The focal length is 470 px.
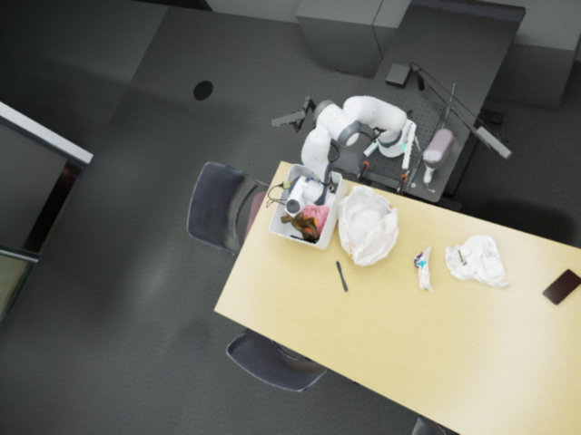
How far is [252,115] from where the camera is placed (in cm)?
412.3

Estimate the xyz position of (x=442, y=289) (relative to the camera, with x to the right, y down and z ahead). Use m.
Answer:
(0.695, 0.330, 2.164)

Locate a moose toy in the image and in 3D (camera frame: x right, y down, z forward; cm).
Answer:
(300, 217), at (5.0, 0.2, 248.6)

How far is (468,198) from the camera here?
10.647ft

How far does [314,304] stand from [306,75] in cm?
235.9

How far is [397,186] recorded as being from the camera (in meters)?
2.431

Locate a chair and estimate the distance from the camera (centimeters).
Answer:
(290, 374), 227.0 centimeters

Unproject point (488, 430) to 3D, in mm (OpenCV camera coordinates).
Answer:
(811, 874, 1935)

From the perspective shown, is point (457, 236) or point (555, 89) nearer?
point (457, 236)

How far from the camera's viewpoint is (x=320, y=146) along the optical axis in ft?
6.301

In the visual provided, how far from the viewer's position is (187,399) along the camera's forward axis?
11.616 feet

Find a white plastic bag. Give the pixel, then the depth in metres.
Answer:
(359, 228), 2.393 metres

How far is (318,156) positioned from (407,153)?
0.673 metres

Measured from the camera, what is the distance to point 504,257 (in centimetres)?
210.9

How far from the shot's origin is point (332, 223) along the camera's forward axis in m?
2.402

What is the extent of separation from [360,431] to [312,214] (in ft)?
5.079

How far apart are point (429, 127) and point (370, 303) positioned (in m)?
0.950

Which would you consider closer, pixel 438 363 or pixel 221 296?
pixel 438 363

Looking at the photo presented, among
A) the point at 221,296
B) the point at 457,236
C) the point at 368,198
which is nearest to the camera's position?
the point at 457,236

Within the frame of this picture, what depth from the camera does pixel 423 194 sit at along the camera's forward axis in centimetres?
236.6
